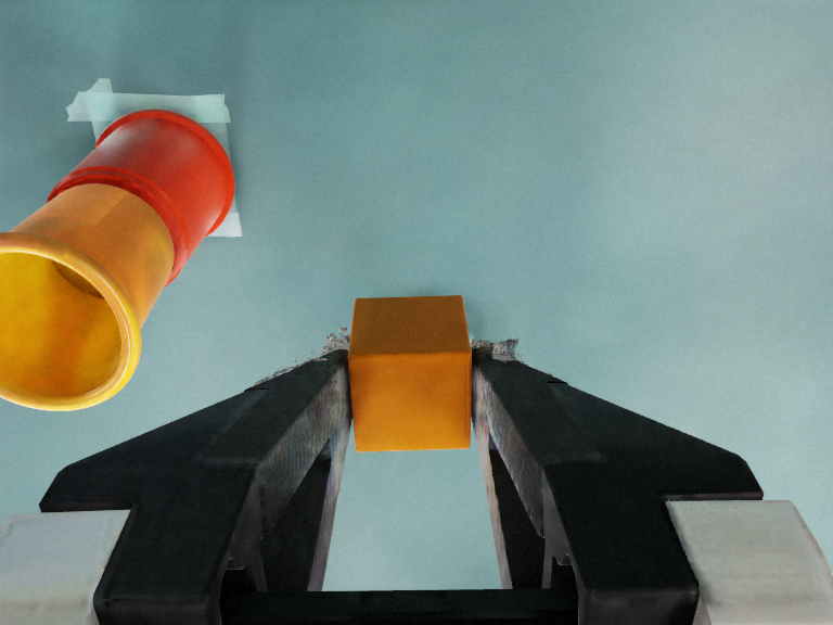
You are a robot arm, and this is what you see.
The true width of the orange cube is 2.4 cm.
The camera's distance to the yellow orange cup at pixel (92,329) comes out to 26.0 cm.
